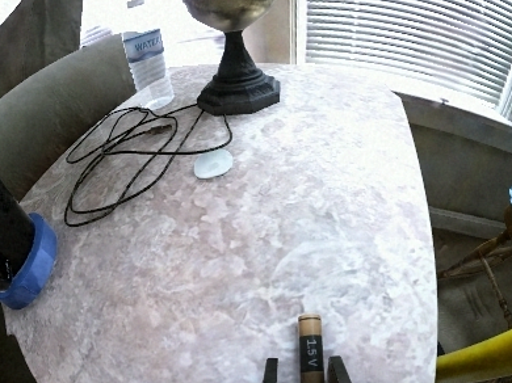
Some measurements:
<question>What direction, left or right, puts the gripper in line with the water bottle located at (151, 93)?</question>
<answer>The side of the gripper that the water bottle located at (151, 93) is on is the left.</answer>
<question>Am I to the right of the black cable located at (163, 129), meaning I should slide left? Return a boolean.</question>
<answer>True</answer>
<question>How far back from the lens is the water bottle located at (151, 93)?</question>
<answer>The water bottle located at (151, 93) appears at a camera distance of 0.336 m.</answer>
